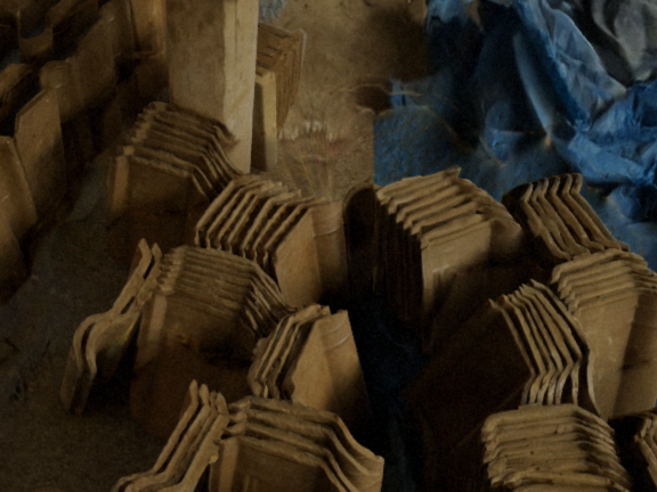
[request] What depth would a depth sensor at the camera report for the stacked tiles at [195, 139]?
1. 1586 cm
2. 159 cm
3. 737 cm
4. 342 cm
[reply] 2. 159 cm
[request] which is nearer, the surface at [416, 131] or the surface at [310, 308]
1. the surface at [416, 131]
2. the surface at [310, 308]
[reply] 2. the surface at [310, 308]
[request] does the camera sit more than 90 cm from the surface at [75, 316]
1. Yes
2. No
[reply] 1. Yes
[request] I'm trying to figure out if the surface at [387, 470] or the surface at [76, 240] is closer to the camera. Which?
1. the surface at [76, 240]
2. the surface at [387, 470]
[reply] 2. the surface at [387, 470]
[request] quick check: the surface at [193, 433] or the surface at [389, 369] closer to cam?
1. the surface at [193, 433]
2. the surface at [389, 369]
[reply] 1. the surface at [193, 433]
